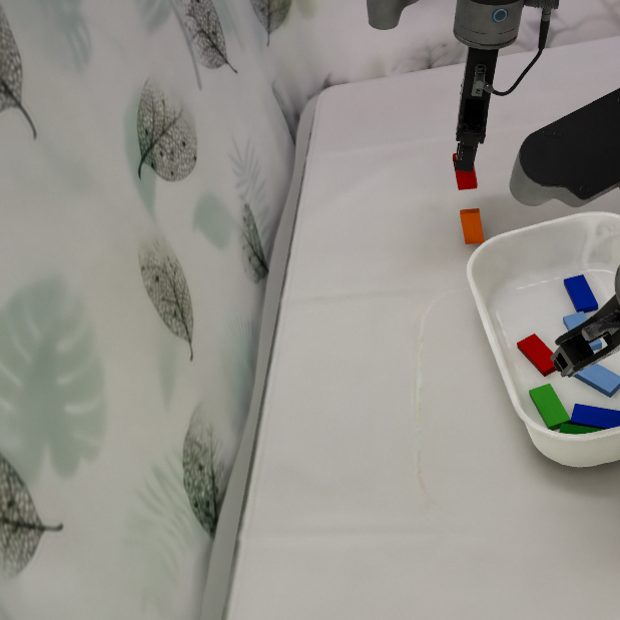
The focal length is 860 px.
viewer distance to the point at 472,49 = 0.751 meters
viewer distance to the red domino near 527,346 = 0.780 meters
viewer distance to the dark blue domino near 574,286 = 0.814 meters
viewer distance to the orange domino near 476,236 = 0.898 meters
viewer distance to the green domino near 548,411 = 0.727 meters
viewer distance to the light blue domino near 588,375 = 0.741 meters
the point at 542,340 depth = 0.790 meters
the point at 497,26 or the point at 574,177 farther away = The point at 497,26
